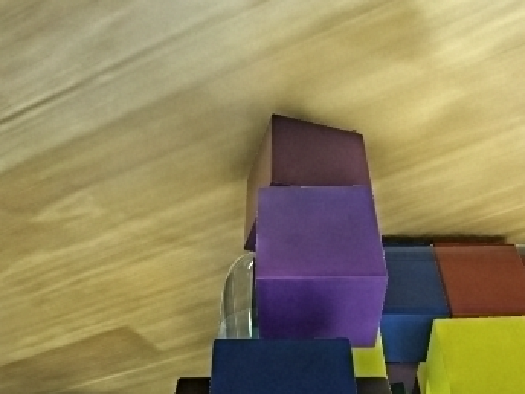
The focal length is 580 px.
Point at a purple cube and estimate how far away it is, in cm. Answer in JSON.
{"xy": [295, 263], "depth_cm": 11.3}
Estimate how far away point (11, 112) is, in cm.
15.1
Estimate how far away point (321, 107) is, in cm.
14.9
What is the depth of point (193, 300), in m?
0.204
